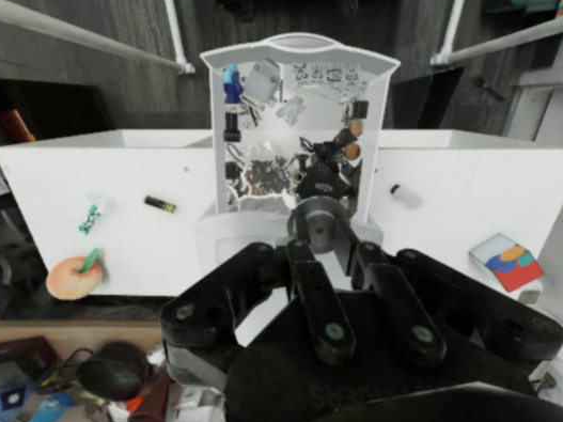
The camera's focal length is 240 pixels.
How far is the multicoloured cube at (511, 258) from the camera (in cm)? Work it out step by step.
Real span ~ 7.0 cm
Opposite edges: (489, 276), (525, 247)
Apparent span = sqrt((525 - 489)**2 + (276 - 247)**2) = 46 px
Depth = focal length * real span / apparent span = 240 * 7.0 / 46 = 36.5 cm
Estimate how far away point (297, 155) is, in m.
0.258
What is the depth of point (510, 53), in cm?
101.9
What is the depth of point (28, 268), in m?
1.254
